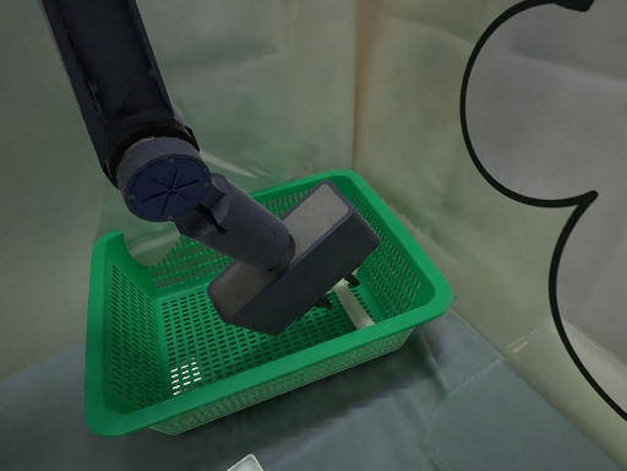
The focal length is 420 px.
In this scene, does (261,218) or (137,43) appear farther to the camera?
(261,218)

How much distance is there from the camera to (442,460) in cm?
39.7

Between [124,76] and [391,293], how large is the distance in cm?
36.4

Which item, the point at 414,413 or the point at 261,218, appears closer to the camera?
the point at 261,218

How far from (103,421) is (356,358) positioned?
0.243 m

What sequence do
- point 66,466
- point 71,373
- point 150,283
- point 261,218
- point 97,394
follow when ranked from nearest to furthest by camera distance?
1. point 261,218
2. point 97,394
3. point 66,466
4. point 71,373
5. point 150,283

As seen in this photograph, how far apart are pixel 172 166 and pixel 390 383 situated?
339mm

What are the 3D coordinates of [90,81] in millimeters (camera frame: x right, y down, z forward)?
(-114, -78, 215)

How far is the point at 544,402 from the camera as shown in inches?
16.90

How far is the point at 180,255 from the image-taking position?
1.794 feet

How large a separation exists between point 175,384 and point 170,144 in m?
0.327

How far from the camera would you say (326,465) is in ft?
1.317

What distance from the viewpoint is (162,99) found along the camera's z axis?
24.1cm

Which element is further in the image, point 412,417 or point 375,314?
point 375,314

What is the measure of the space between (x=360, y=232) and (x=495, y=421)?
0.237 m

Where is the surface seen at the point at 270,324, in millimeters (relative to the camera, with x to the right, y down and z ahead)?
(-41, 85, 402)

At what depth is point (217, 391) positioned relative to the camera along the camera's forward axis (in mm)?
348

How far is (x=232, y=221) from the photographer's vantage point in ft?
0.898

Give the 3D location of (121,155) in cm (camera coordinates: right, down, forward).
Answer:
(-11.0, -4.6, 24.3)

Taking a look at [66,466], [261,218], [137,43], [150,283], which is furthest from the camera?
[150,283]

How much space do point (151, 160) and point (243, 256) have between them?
10.6 centimetres

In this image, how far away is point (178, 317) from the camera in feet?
1.773

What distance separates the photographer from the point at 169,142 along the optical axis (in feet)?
0.774
